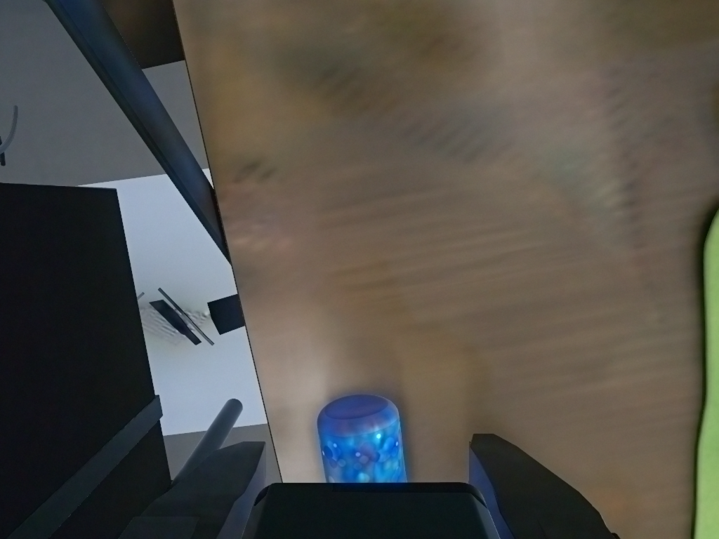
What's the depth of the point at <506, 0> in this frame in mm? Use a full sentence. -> The camera is separated from the point at <506, 0> by 130mm.
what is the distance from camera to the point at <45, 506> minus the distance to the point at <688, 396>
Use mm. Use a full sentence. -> The point at <45, 506> sits deeper in the scene than the point at <688, 396>, by 287mm.
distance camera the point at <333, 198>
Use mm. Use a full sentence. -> The camera sees the point at <333, 198> at a depth of 137mm.
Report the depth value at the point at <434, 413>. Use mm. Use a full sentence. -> The point at <434, 413> sits 145mm from the camera.
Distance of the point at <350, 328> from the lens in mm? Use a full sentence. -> The point at <350, 328> has a depth from the camera of 142mm.
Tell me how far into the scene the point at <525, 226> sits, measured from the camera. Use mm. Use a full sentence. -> The point at <525, 226> sits 138mm from the camera.
